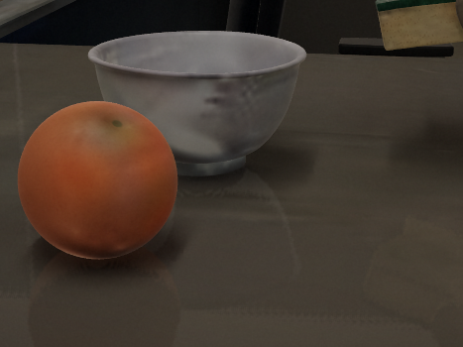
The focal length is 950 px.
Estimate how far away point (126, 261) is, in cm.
44.6
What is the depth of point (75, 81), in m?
0.78
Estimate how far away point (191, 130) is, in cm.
52.3
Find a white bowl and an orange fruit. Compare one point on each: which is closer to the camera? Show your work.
White bowl: at (210, 114), depth ≈ 51.8 cm
Orange fruit: at (69, 184), depth ≈ 41.2 cm
Comparison: 41.2 < 51.8
Closer to the camera: orange fruit
